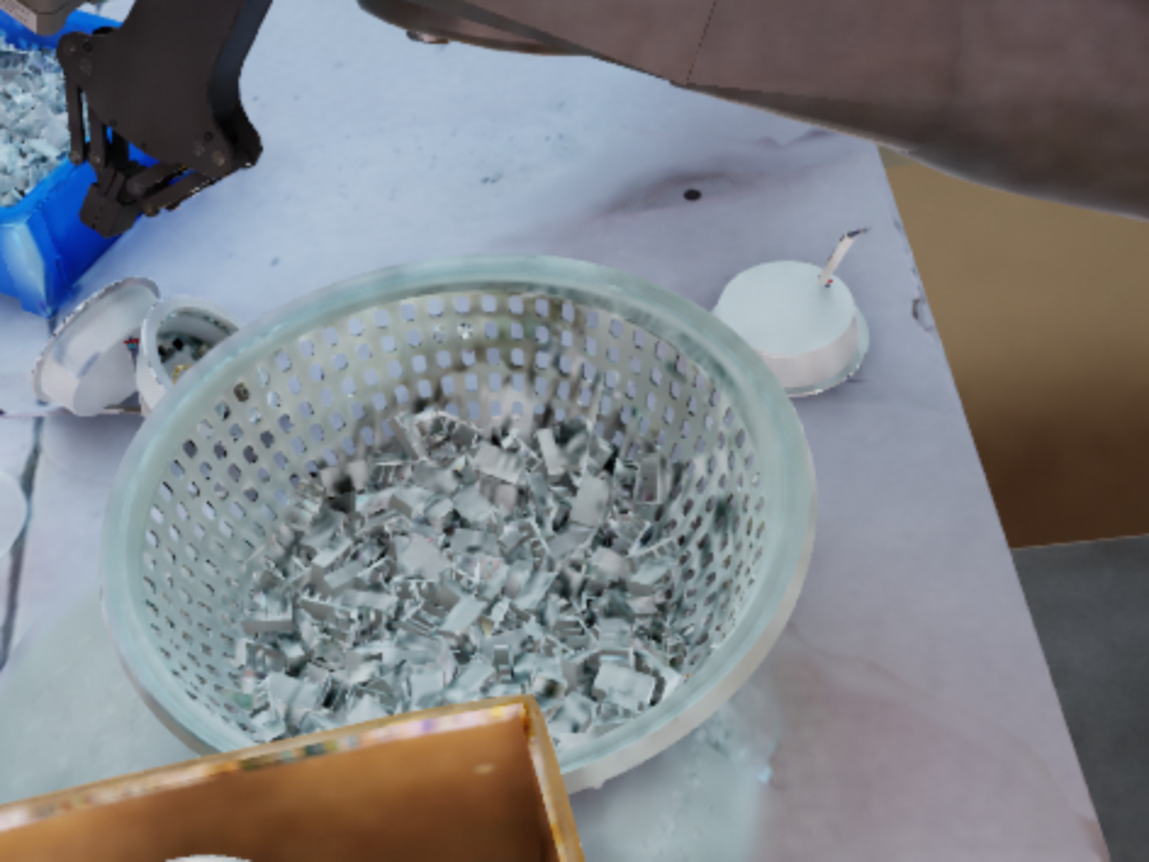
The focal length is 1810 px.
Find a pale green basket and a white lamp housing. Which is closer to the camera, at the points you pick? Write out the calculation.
Pale green basket: pixel (651, 308), depth ≈ 70.4 cm
White lamp housing: pixel (69, 368), depth ≈ 78.2 cm
Comparison: 70.4 < 78.2
Closer to the camera: pale green basket
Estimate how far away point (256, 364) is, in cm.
71.6
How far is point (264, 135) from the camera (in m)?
0.956
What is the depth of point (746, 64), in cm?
28.3
